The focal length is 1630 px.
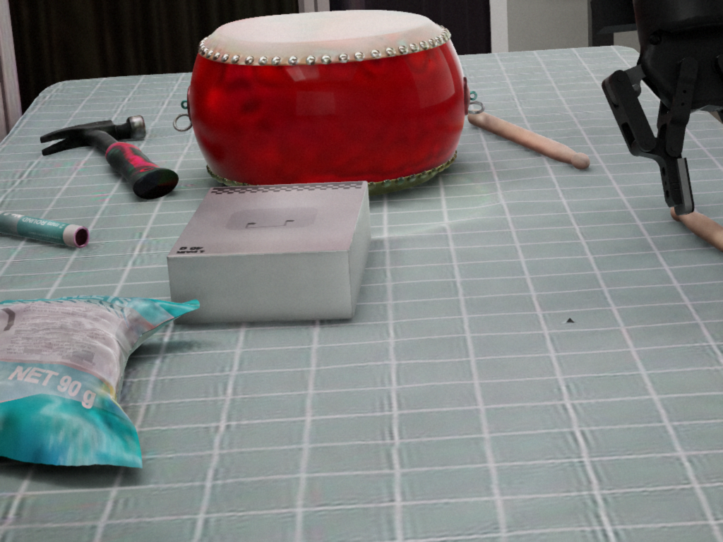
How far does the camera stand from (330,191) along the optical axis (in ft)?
3.79

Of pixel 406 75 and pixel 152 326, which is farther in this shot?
pixel 406 75

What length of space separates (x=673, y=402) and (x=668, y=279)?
215mm

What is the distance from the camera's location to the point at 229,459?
831mm

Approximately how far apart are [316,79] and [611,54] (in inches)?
28.14

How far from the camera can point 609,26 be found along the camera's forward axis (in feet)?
3.90

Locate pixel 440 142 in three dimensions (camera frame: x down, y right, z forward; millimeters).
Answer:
(-105, 65, 1330)

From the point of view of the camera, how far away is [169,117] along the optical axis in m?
1.70

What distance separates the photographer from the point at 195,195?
4.482 ft

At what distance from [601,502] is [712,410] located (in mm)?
125

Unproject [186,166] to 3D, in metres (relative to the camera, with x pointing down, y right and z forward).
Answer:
(-0.095, -0.158, 1.472)

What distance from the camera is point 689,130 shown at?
1487 mm

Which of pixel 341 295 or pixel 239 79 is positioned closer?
pixel 341 295

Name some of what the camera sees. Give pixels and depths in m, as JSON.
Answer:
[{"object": "wooden drumstick", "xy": [495, 125], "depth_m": 1.506}, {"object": "red drum", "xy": [251, 72], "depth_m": 1.288}, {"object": "grey box", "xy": [312, 303], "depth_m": 1.028}]

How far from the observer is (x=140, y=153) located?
56.55 inches

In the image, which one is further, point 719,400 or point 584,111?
point 584,111

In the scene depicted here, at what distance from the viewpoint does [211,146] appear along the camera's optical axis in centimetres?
133.4

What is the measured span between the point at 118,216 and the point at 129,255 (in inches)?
4.69
